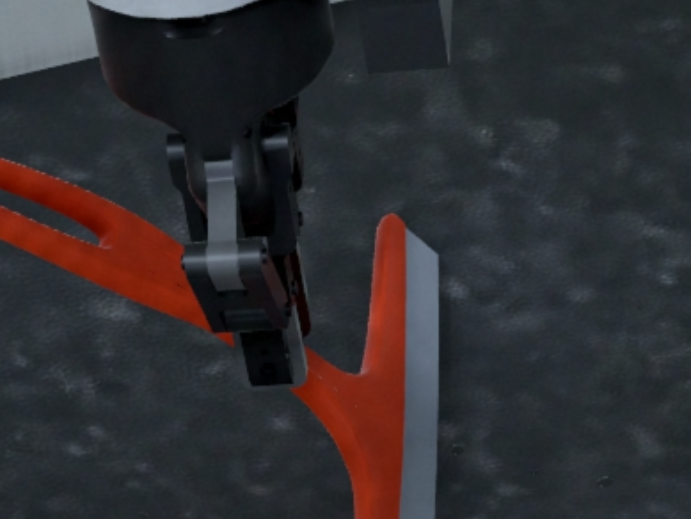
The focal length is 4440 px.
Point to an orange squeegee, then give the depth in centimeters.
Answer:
[391,409], 152.3 centimeters

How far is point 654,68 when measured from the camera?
1.72 m

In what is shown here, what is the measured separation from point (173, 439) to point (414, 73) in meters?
0.22

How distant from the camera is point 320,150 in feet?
5.54

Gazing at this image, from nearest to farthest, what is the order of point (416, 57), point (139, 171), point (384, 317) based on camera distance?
point (416, 57) < point (384, 317) < point (139, 171)

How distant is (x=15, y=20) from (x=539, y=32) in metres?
0.21

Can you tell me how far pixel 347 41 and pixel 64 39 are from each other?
0.363ft

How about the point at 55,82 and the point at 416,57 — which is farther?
the point at 55,82

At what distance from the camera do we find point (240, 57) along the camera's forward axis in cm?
136.8

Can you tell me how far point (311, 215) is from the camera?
166.0 centimetres

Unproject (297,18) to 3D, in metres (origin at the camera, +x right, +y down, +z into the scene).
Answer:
(-0.015, -0.074, 1.373)

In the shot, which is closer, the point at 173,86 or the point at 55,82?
the point at 173,86

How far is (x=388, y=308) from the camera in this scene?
5.121 feet

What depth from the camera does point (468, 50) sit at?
5.679ft

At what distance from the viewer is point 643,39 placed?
5.694 feet

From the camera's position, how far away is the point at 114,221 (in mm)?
1466

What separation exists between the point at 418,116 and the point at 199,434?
0.19m

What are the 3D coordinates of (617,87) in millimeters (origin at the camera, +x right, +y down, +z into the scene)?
(105, -66, 1714)
